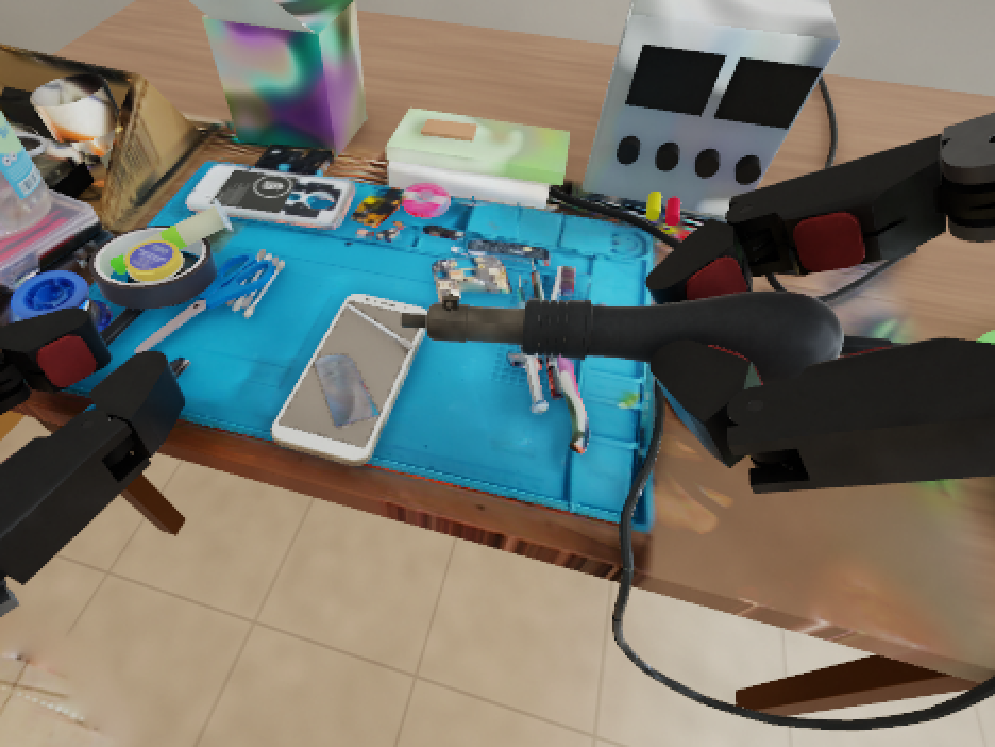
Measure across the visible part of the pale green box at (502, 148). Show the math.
Real size ~ 17.3 cm
Edge pixels: (393, 133), (567, 158)
Size in pixels = sqrt((567 - 393)**2 + (158 - 133)**2) = 176 px
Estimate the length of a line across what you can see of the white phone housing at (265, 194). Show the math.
Real size ~ 15.6 cm
Edge pixels: (196, 185), (350, 206)
Size in pixels = sqrt((350 - 196)**2 + (206 - 185)**2) = 155 px
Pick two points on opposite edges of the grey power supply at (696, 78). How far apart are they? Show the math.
Real size ~ 15.5 cm
Edge pixels: (616, 57), (803, 107)
Size in pixels = sqrt((803 - 616)**2 + (107 - 57)**2) = 194 px
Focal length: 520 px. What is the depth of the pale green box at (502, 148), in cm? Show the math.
Distance from the camera = focal length * real size / size in pixels = 520 * 17.3 / 176 = 51.1 cm
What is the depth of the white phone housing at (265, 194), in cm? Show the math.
Distance from the camera = focal length * real size / size in pixels = 520 * 15.6 / 155 = 52.3 cm
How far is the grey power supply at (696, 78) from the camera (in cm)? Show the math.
Distance from the camera = focal length * real size / size in pixels = 520 * 15.5 / 194 = 41.5 cm
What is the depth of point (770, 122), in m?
0.432
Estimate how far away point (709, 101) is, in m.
0.435
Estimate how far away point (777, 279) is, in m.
0.450
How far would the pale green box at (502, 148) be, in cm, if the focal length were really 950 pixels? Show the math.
Distance from the camera = focal length * real size / size in pixels = 950 * 17.3 / 176 = 93.4 cm
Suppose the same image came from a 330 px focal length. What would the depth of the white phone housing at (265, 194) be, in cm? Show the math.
Distance from the camera = focal length * real size / size in pixels = 330 * 15.6 / 155 = 33.2 cm
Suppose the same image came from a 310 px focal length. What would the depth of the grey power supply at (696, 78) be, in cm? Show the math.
Distance from the camera = focal length * real size / size in pixels = 310 * 15.5 / 194 = 24.8 cm
